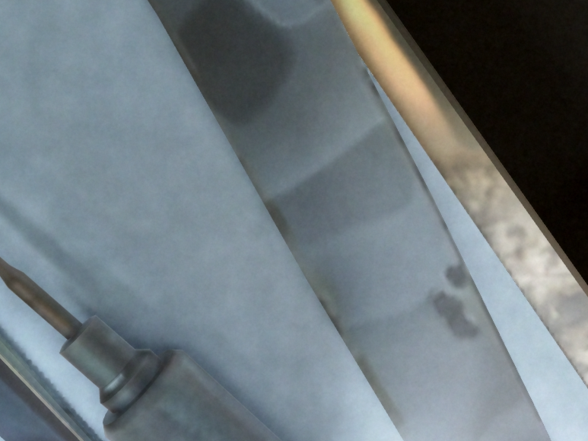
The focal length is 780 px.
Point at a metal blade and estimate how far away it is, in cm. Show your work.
Location: (388, 263)
Edges: (318, 299), (446, 226)
Apparent size = sqrt((446 - 318)^2 + (299 - 226)^2) = 147 px
Physical size ≈ 2.2 cm
Depth = focal length * physical size / apparent size = 780 * 2.2 / 147 = 11.7 cm
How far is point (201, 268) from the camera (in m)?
0.117
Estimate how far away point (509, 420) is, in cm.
12.4
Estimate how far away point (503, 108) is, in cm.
83.6
